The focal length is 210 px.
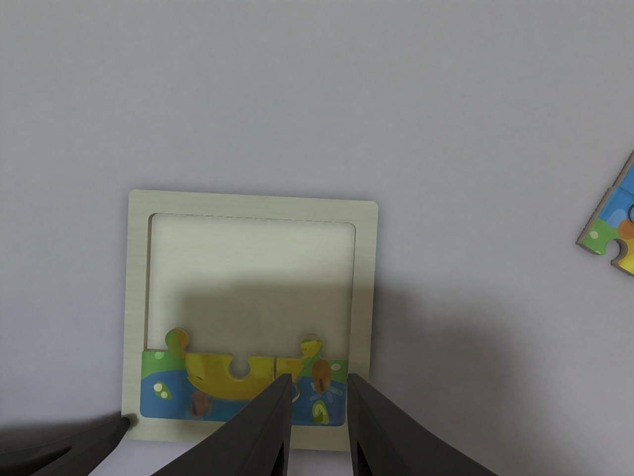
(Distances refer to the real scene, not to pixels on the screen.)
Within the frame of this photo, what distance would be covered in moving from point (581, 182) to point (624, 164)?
0.068 ft

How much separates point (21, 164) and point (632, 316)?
0.930ft

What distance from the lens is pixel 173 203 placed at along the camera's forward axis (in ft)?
0.289

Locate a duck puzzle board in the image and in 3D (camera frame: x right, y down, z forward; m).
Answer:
(317, 275), at (0.000, 0.016, 0.090)

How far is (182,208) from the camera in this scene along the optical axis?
88 millimetres

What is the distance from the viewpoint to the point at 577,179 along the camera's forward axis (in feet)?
0.302

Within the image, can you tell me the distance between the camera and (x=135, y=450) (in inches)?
3.72

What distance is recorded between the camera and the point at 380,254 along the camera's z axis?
0.093 meters

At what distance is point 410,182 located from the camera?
92 mm

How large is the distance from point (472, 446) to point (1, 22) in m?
0.285

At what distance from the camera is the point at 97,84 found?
9.2 cm

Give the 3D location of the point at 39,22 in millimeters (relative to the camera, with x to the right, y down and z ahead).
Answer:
(-123, -96, 92)

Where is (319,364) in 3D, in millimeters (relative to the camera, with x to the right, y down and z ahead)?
(1, 55, 89)

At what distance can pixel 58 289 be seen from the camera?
93 millimetres

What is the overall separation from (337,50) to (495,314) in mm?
138
